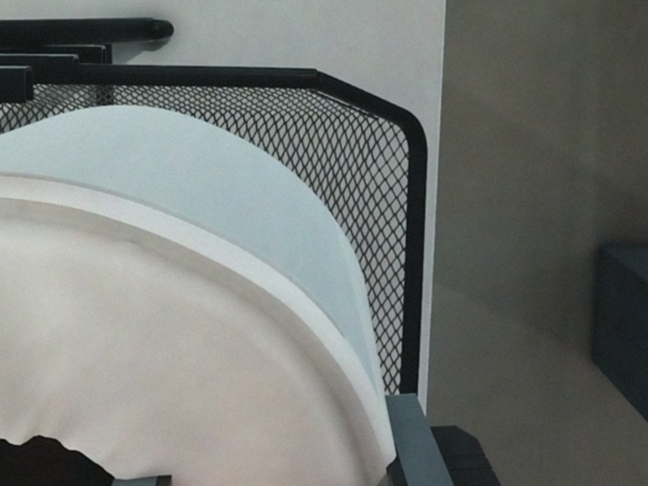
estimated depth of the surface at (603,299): 1.29 m
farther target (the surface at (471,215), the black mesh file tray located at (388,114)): the surface at (471,215)
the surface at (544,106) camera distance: 1.27 m
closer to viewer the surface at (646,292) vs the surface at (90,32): the surface at (90,32)
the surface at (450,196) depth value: 1.28 m
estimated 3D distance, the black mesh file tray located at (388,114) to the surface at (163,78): 0.08 m
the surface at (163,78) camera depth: 0.35 m
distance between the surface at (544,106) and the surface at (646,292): 0.25 m
